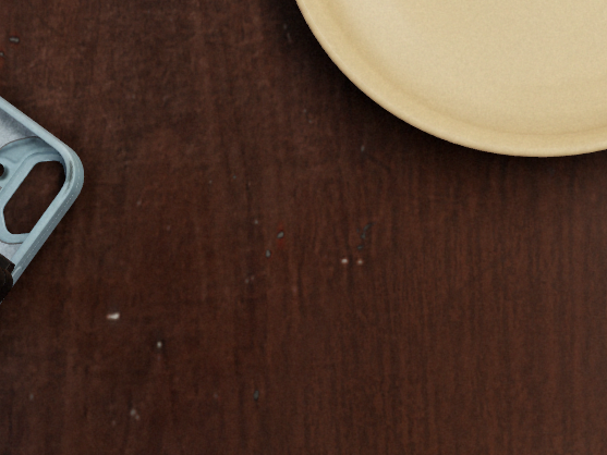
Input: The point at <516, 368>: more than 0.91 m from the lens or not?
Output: nope
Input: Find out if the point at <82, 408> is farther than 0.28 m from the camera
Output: yep
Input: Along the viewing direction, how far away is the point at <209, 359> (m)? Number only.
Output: 0.456
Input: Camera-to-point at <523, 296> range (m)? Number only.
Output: 0.432
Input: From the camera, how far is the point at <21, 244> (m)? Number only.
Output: 0.472
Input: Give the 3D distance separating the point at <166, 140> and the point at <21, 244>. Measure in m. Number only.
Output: 0.070
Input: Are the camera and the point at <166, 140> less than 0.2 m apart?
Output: nope
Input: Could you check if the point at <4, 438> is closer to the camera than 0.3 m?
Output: nope
